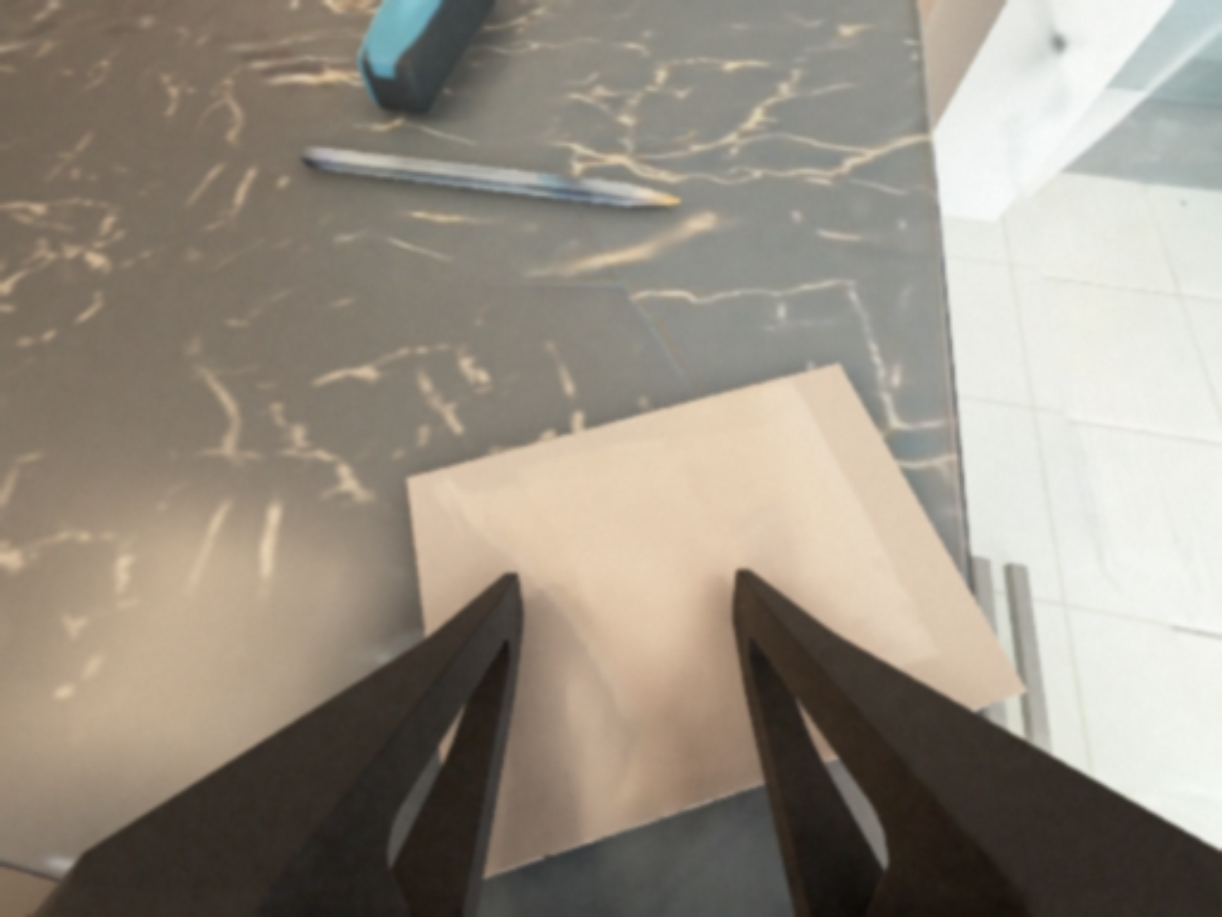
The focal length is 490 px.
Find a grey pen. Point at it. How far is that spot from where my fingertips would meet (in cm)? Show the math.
Where the fingertips would meet: pixel (627, 592), depth ≈ 11.4 cm
Grey pen: pixel (621, 197), depth ≈ 17.4 cm
Forward = object depth - fingertip depth = 17.4 - 11.4 = 6.0 cm
Right of the fingertips ≈ 0.0 cm
Down from the fingertips ≈ -12.3 cm
Straight-line distance = √(forward² + right² + down²) = √(6.0² + 0.0² + (-12.3)²) = 13.7 cm
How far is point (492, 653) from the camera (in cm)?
9.0
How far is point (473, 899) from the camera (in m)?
0.08
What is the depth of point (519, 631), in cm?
11.1
